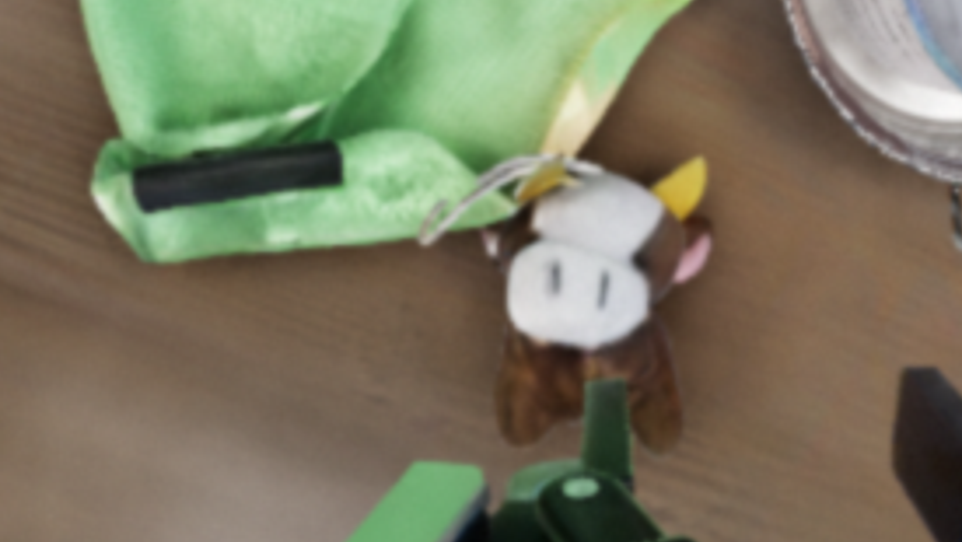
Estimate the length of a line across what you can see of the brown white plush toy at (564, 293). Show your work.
Actual size ≈ 6.0 cm
Edge pixels: (562, 422), (568, 157)
Size in pixels = √((568 − 562)² + (422 − 157)²) = 265 px
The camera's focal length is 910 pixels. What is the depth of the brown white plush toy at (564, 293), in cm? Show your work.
Depth = focal length × actual size / size in pixels = 910 × 6.0 / 265 = 20.6 cm
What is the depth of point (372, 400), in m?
0.235
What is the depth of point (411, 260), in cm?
22.0
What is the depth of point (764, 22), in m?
0.199
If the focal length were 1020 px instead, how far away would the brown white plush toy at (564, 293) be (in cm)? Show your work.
Depth = focal length × actual size / size in pixels = 1020 × 6.0 / 265 = 23.1 cm
